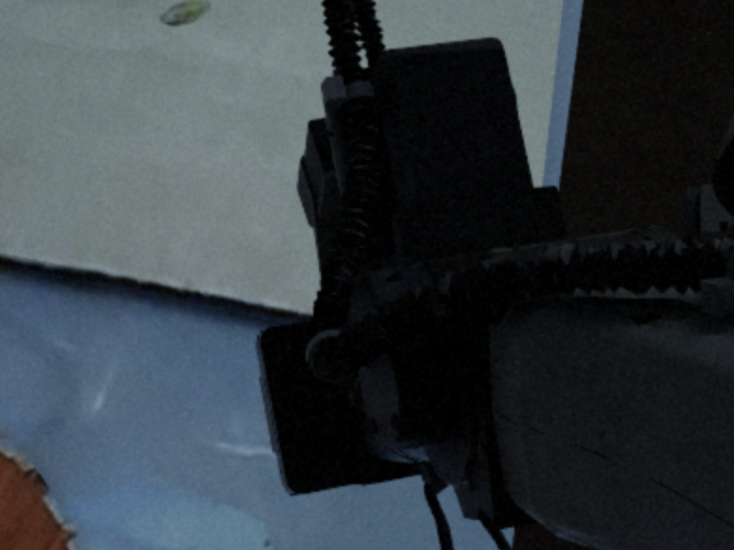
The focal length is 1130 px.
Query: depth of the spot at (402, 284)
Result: 0.298 meters
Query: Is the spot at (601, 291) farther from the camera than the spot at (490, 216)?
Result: no
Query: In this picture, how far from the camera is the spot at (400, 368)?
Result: 0.268 meters
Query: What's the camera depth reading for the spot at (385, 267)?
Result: 0.364 meters
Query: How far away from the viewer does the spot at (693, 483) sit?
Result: 0.190 meters
